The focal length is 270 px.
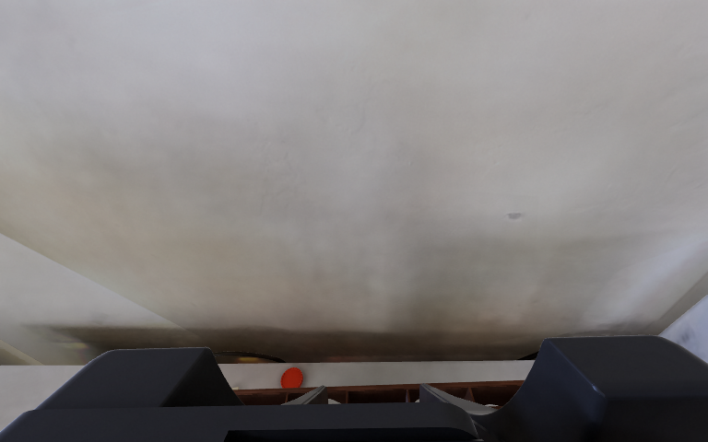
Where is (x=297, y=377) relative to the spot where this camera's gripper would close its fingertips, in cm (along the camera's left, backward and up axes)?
(9.1, -25.3, -13.7)

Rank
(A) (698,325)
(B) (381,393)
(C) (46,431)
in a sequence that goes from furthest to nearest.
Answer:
(A) (698,325) > (B) (381,393) > (C) (46,431)

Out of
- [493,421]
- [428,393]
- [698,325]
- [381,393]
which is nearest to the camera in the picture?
[493,421]

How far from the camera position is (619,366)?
3.8cm

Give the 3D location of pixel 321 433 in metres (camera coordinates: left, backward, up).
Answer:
(0.004, -0.031, -0.024)

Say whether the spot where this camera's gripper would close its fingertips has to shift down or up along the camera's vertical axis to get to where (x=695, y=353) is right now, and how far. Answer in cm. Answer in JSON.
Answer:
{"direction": "down", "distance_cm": 6.2}

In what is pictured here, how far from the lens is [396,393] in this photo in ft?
0.510

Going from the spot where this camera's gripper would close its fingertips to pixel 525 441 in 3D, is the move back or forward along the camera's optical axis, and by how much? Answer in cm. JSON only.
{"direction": "back", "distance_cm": 8.8}

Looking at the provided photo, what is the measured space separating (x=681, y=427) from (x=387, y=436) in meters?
0.040

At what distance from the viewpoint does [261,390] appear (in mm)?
156

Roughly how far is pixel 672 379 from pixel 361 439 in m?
0.041

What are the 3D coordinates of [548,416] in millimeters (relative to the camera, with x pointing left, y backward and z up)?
(-32, -44, -32)

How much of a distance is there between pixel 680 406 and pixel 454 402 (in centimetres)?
6.9

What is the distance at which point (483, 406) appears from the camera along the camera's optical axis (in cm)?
8.6

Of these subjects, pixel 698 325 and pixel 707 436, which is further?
pixel 698 325

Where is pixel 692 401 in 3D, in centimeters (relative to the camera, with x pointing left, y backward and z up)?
(-4.3, -3.4, -2.3)

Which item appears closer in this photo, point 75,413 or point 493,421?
point 75,413

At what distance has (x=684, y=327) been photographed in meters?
0.331

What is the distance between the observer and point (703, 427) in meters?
0.036

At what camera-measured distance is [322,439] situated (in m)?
0.032

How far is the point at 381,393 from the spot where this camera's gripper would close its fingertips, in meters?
0.021

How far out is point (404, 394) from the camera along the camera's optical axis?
0.156 meters

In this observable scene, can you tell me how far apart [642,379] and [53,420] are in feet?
0.246

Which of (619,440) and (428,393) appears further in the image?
(428,393)

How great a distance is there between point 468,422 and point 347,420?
0.014 meters

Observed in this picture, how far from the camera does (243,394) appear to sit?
15.6cm
